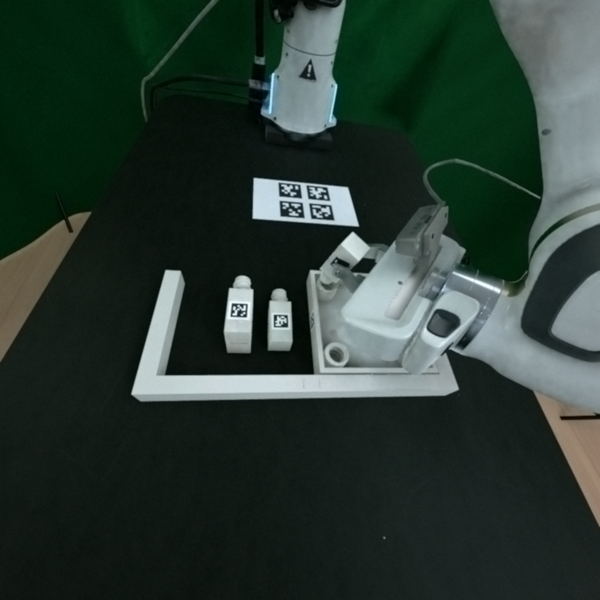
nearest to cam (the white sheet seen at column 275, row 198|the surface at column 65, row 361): The surface at column 65, row 361
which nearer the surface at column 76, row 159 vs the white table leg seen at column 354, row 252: The white table leg seen at column 354, row 252
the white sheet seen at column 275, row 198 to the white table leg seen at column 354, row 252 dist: 12 inches
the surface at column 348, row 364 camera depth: 15 inches
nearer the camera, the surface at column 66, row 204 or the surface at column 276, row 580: The surface at column 276, row 580
